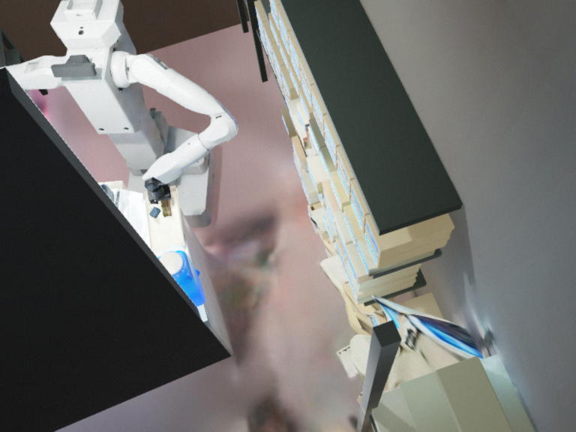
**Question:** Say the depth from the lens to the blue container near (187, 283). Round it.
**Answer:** roughly 248 centimeters

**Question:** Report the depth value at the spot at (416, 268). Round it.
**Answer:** roughly 275 centimeters

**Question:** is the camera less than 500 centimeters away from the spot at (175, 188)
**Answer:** yes

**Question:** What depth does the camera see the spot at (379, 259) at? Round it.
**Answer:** roughly 234 centimeters

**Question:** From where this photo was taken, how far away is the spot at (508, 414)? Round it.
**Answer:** roughly 220 centimeters

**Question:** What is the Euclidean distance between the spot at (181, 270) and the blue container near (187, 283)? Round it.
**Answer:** roughly 9 centimeters

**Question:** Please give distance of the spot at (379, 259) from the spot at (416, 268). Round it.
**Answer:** roughly 47 centimeters

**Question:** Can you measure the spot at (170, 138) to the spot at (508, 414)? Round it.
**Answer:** roughly 235 centimeters

